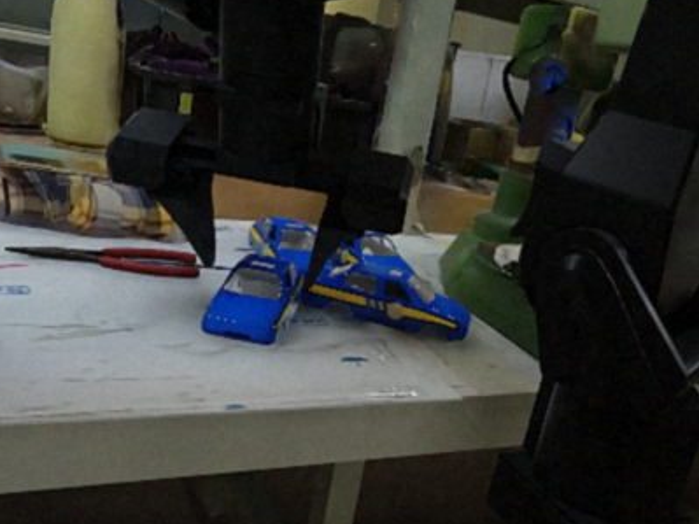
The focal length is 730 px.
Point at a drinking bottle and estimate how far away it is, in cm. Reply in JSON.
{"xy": [100, 39], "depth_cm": 67.7}
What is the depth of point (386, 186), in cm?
43.5
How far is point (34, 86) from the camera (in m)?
0.719
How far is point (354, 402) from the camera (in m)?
0.413
